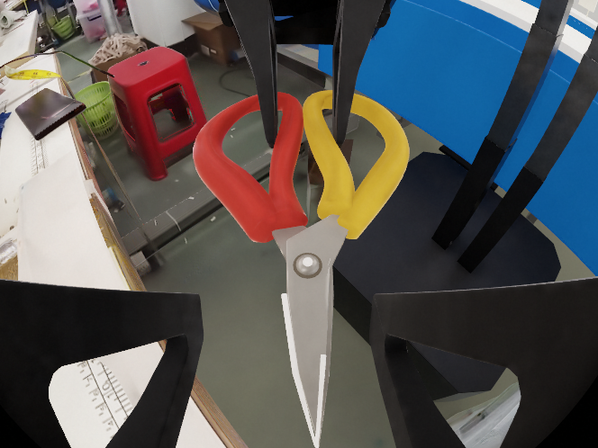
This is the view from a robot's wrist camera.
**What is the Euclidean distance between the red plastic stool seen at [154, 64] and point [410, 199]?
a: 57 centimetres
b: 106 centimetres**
b

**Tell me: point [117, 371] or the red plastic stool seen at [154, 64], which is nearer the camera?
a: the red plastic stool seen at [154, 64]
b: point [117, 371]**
b

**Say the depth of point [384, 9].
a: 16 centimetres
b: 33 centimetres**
a

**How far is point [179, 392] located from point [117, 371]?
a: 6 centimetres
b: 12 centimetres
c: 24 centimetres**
b

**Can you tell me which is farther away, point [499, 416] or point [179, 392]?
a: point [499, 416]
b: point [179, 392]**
a

